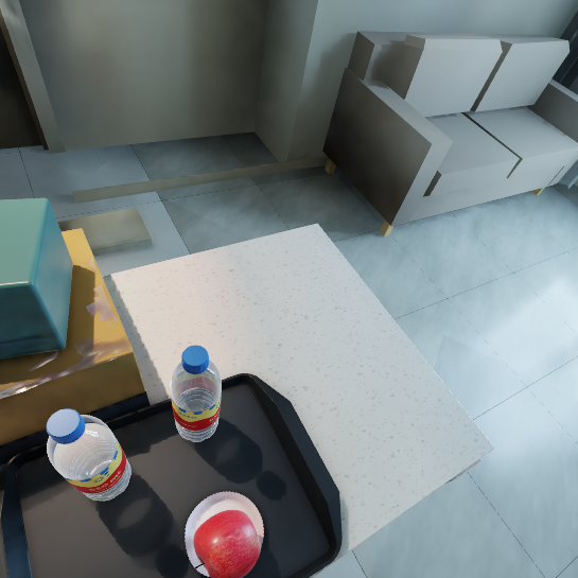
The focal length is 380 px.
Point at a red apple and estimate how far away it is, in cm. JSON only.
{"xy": [219, 543], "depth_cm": 43.9}
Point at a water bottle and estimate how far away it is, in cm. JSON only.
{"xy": [83, 466], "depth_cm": 39.0}
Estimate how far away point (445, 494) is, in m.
1.490
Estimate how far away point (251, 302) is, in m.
0.757
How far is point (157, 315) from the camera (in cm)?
69.9
